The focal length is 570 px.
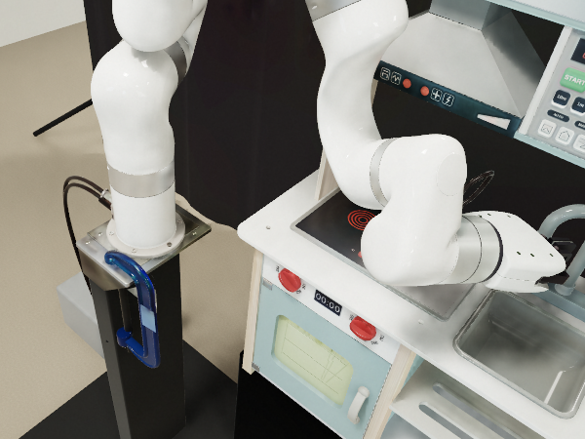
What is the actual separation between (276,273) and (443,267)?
378 millimetres

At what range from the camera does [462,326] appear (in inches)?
30.71

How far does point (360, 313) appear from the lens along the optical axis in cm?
77.9

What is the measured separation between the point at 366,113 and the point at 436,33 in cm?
17.0

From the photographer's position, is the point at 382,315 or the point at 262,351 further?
the point at 262,351

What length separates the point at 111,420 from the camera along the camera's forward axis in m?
1.439

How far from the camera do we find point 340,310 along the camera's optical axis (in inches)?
33.08

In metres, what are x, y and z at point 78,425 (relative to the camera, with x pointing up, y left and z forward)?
(-0.529, 0.549, 1.419)

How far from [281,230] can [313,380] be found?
0.965ft

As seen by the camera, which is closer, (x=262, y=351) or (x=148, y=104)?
(x=148, y=104)

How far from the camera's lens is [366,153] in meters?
0.592

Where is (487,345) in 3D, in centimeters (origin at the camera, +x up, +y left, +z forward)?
(-18.2, -28.1, 83.0)

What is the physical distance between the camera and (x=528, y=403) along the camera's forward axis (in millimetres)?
700

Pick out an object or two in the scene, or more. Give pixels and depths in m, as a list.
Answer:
- oven door (353, 376): 0.898 m
- faucet spout (566, 215): 0.732 m
- sink basin (539, 374): 0.803 m

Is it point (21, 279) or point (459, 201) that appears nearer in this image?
point (459, 201)

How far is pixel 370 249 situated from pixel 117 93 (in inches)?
14.26

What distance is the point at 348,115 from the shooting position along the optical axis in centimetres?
60.7

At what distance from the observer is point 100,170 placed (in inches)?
87.62
